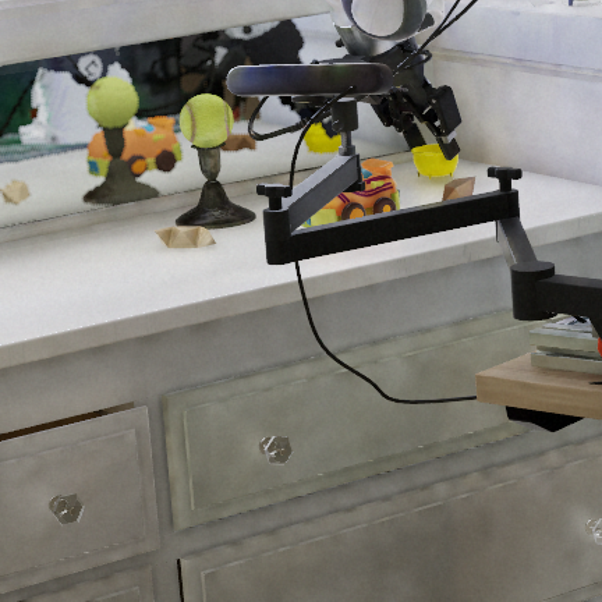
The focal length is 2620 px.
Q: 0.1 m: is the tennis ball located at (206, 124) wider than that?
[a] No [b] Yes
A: a
